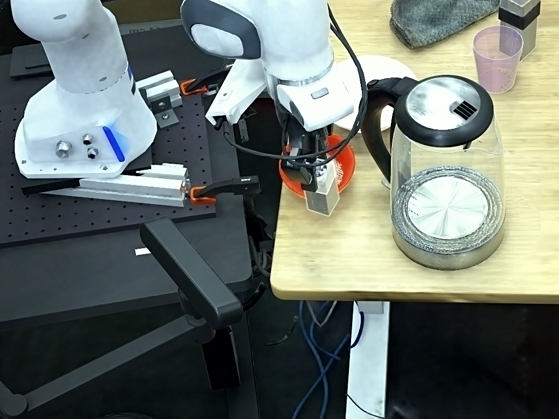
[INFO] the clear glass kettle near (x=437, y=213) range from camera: 1.49 m.
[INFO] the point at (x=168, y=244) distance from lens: 1.31 m.
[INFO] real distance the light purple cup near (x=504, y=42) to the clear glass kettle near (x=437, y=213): 0.41 m.
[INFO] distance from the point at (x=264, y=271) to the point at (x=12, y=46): 1.64 m.
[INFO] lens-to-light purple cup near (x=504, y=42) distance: 1.77 m.
